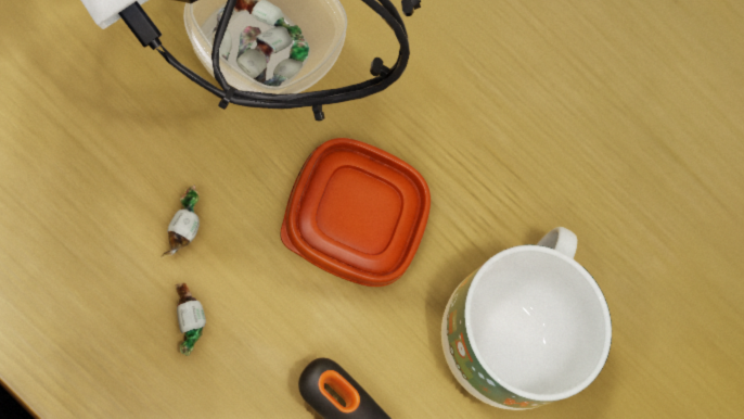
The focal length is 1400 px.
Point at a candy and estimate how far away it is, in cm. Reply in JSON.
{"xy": [184, 219], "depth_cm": 108.3}
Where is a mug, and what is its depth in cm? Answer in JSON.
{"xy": [500, 337], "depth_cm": 113.6}
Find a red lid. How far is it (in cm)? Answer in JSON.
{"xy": [372, 190], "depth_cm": 114.6}
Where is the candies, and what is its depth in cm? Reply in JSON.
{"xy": [267, 15], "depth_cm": 115.2}
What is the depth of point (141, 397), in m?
1.045
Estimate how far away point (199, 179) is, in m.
1.113
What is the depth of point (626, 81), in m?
1.260
